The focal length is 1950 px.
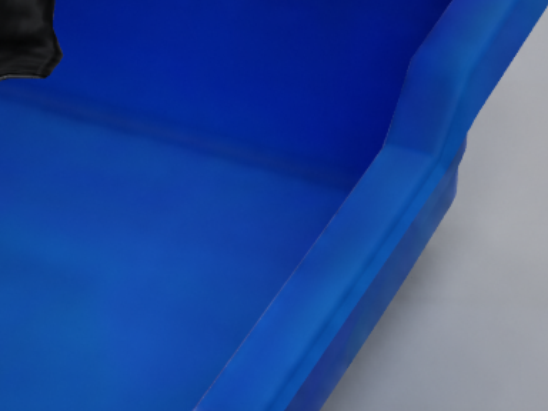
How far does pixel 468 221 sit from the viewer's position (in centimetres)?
42.1

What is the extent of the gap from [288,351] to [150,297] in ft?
0.381

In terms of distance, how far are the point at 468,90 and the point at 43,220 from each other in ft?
0.428

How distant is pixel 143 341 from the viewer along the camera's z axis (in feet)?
1.300

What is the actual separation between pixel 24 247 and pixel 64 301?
20mm

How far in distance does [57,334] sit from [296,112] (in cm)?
7.3

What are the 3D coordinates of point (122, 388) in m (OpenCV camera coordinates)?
(-0.030, 0.036, 0.387)

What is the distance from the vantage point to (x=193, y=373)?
1.275ft

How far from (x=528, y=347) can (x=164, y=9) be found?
11.1 cm

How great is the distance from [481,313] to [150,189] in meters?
0.081

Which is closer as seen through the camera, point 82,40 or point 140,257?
point 140,257

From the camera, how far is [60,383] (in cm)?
38.9

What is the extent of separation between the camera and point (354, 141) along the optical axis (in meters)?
0.423

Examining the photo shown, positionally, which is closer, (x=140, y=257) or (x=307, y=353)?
(x=307, y=353)

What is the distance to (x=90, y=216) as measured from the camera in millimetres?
427

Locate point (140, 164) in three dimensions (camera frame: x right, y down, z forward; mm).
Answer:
(-30, -9, 439)

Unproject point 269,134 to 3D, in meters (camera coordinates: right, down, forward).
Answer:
(-0.001, -0.016, 0.433)

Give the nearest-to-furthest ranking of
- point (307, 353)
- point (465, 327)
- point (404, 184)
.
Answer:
1. point (307, 353)
2. point (404, 184)
3. point (465, 327)

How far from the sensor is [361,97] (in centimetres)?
41.7

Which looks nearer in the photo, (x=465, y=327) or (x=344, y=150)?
(x=465, y=327)

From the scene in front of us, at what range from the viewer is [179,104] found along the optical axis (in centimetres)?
44.1

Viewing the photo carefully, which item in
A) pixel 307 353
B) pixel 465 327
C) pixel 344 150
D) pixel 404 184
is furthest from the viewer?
pixel 344 150

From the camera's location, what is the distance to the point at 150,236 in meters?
0.421
